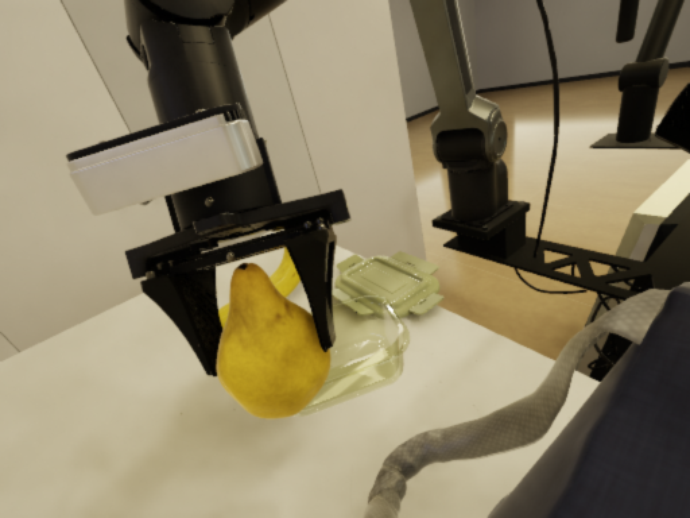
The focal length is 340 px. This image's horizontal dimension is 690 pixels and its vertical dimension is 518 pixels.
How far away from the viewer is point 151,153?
0.130 meters

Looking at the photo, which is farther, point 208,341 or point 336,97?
point 336,97

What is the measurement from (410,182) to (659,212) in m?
0.777

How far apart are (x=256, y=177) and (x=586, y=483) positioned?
0.189 meters

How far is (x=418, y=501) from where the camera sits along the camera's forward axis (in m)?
0.231

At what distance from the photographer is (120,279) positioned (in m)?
0.816

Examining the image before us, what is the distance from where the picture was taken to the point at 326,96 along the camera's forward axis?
990 mm

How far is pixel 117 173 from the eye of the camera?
13.3 cm

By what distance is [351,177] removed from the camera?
3.666 ft

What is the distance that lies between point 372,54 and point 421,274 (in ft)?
2.916

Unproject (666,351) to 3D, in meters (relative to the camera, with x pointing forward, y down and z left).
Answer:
(0.067, 0.018, -0.064)

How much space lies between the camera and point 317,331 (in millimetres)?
206

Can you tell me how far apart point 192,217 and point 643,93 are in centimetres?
109.9

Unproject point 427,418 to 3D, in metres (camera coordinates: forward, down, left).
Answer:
(0.281, 0.133, -0.069)

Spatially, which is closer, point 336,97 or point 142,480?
point 142,480

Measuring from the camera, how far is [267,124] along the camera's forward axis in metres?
0.912

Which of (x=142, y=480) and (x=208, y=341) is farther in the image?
(x=142, y=480)
